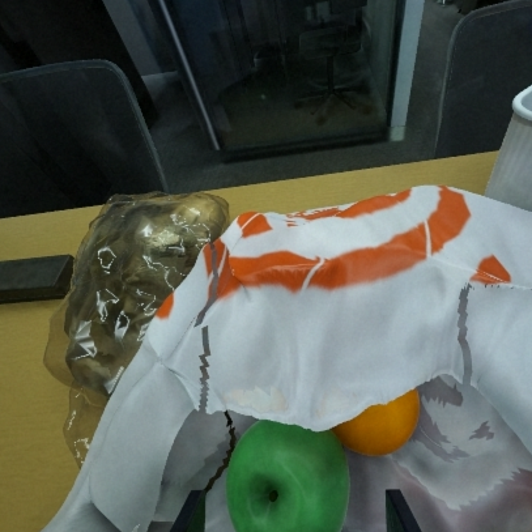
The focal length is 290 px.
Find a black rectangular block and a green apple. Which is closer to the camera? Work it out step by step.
Black rectangular block: at (11, 279), depth ≈ 36.9 cm
Green apple: at (275, 469), depth ≈ 17.0 cm
Comparison: 17.0 < 36.9
Closer: green apple
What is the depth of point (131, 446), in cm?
15.5
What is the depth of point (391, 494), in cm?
13.3
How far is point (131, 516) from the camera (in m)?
0.153
